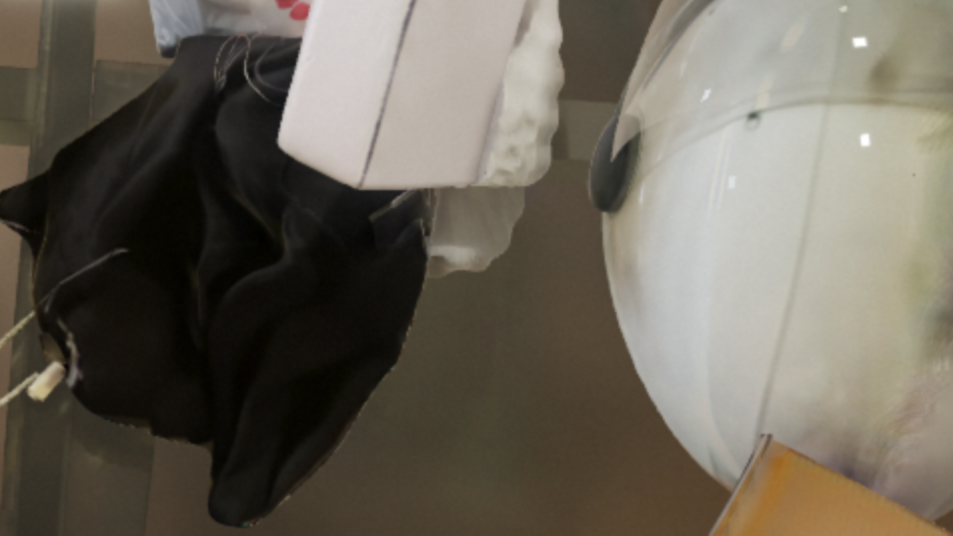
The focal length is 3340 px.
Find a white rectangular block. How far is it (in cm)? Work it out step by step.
Location: (375, 111)
Edges: (306, 20), (504, 75)
Span in the image = √((504 - 306)² + (75 - 20)²) = 205 px
True span ≈ 9.5 cm
Distance from the camera = focal length · true span / span in the image = 3340 · 9.5 / 205 = 154.8 cm
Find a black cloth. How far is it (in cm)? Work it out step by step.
Location: (141, 231)
Edges: (104, 118), (358, 415)
Span in the image = √((358 - 104)² + (415 - 118)²) = 391 px
True span ≈ 19.0 cm
Distance from the camera = focal length · true span / span in the image = 3340 · 19.0 / 391 = 162.3 cm
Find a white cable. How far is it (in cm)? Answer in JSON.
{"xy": [41, 387], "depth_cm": 162.8}
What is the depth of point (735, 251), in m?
1.48
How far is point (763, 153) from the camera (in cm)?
148.1
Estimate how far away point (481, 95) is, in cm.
153.9
